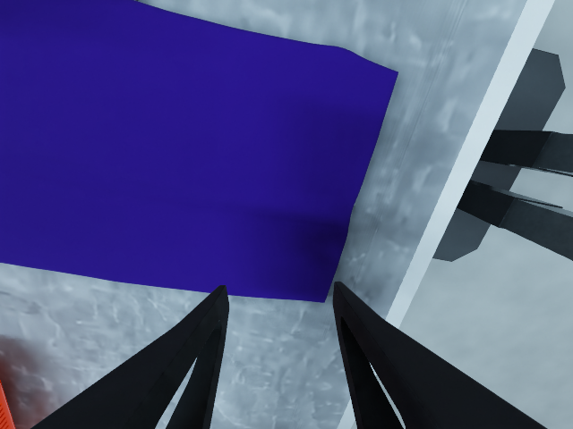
**Question:** How far left or right of the fingertips is the point at (192,285), in cm? Reply in plain English.
**Answer:** With respect to the gripper tips, the lateral displacement of the point at (192,285) is 7.7 centimeters left.

**Question:** Estimate the sideways and vertical offset of the point at (108,308) from the gripper's line of sight. [cm] Reply in plain English.
**Answer:** The in-plane displacement between the gripper axis and the point at (108,308) amounts to 16.2 centimeters left and 9.7 centimeters down.

**Question:** How far is the point at (545,133) displaced sideways from the gripper fingers, in cm? Reply in plain English.
**Answer:** The arm's lateral step to align the jaws with the point at (545,133) is 36.4 centimeters right.

**Question:** In the image, to point at the point at (545,133), up or down for the end effector? Reply in plain English.
**Answer:** Pointing the TCP at the point at (545,133) means moving it in the image up.

